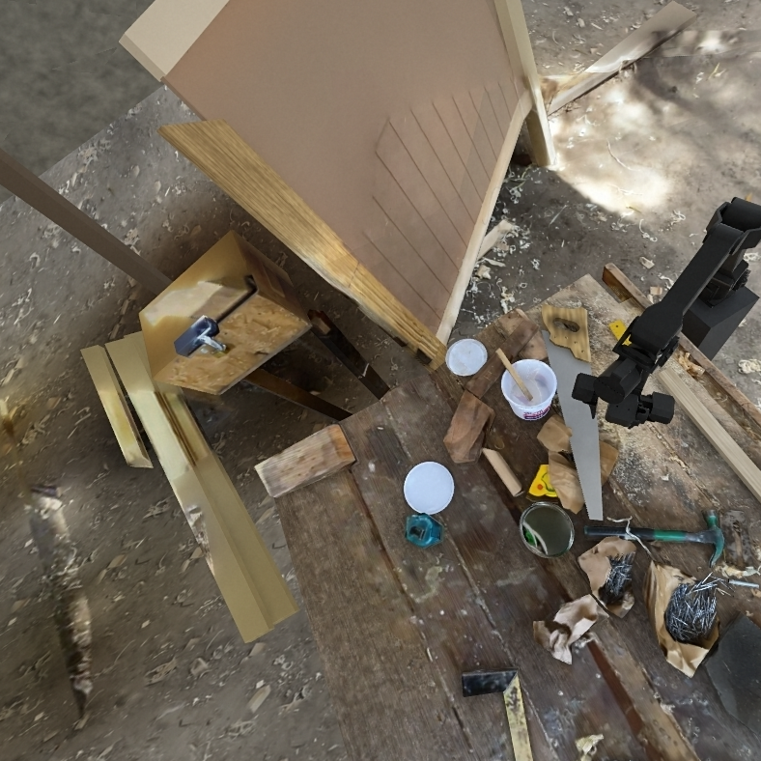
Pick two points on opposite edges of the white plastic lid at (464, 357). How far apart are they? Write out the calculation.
Real size ≈ 11.6 cm
Edges: (451, 371), (480, 342)
Size in the image = √((480 - 451)² + (371 - 342)²) = 41 px
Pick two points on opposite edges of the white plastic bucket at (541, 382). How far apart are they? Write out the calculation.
Real size ≈ 15.1 cm
Edges: (517, 361), (544, 415)
Size in the image = √((544 - 517)² + (415 - 361)²) = 60 px
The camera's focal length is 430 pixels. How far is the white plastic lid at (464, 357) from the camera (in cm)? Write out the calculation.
Distance from the camera = focal length × real size / size in the image = 430 × 11.6 / 41 = 121.7 cm
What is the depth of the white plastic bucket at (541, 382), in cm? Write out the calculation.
Distance from the camera = focal length × real size / size in the image = 430 × 15.1 / 60 = 108.2 cm
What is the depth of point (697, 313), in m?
1.059
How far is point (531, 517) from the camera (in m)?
0.939
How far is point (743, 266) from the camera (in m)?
0.913
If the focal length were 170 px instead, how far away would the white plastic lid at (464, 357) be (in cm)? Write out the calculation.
Distance from the camera = focal length × real size / size in the image = 170 × 11.6 / 41 = 48.1 cm
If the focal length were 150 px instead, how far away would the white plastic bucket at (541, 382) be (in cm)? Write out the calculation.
Distance from the camera = focal length × real size / size in the image = 150 × 15.1 / 60 = 37.8 cm
